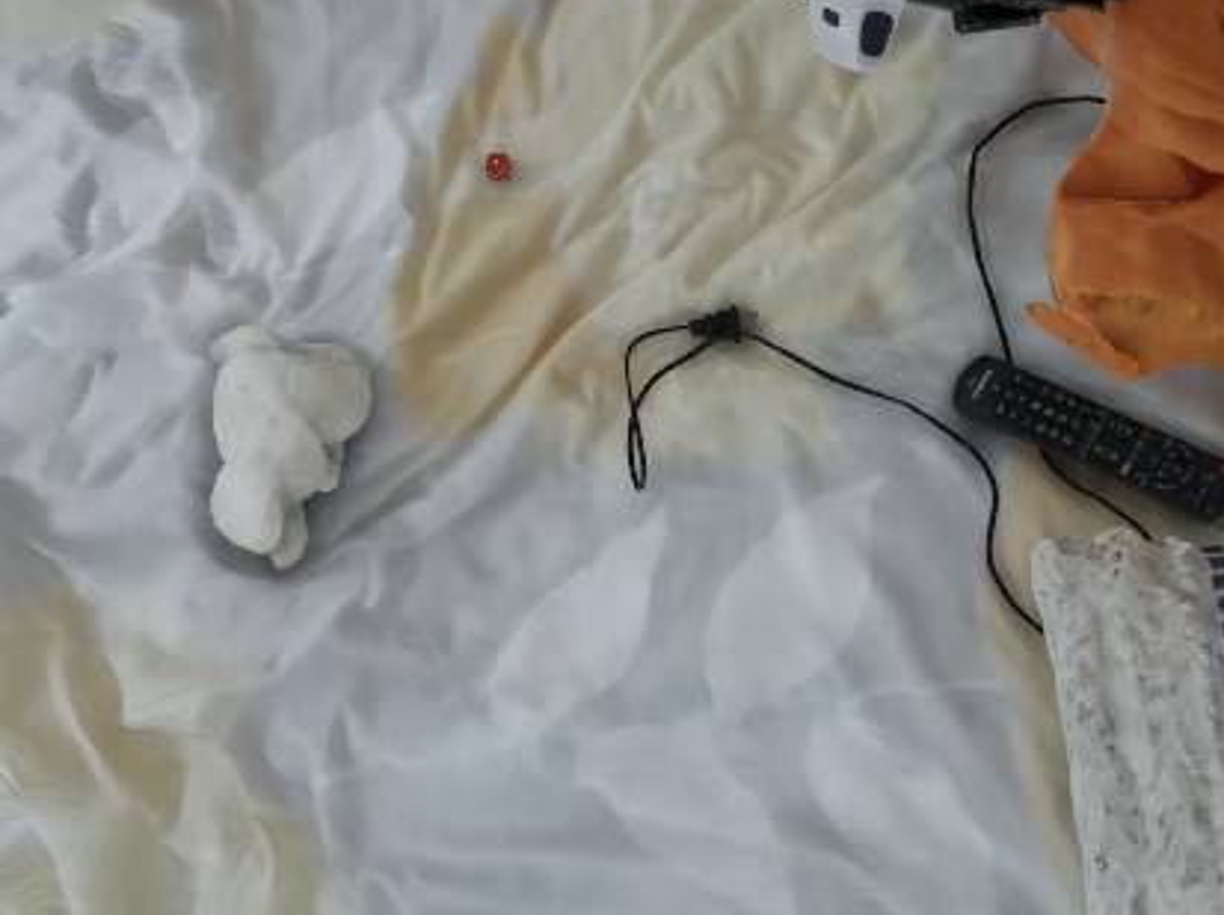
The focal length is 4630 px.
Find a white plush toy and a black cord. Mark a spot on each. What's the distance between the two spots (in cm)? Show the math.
White plush toy: at (274, 430), depth ~ 320.8 cm
Black cord: at (724, 318), depth ~ 328.7 cm
Difference across the image ~ 32.1 cm
Depth difference = 328.7 - 320.8 = 7.9 cm
Straight-line distance = sqrt(difference across the image**2 + depth difference**2) = sqrt(32.1**2 + 7.9**2) = 33.1 cm
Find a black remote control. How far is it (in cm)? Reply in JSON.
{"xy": [1195, 484], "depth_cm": 320.7}
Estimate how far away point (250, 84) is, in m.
3.39
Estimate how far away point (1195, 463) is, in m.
3.22
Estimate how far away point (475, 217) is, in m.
3.34
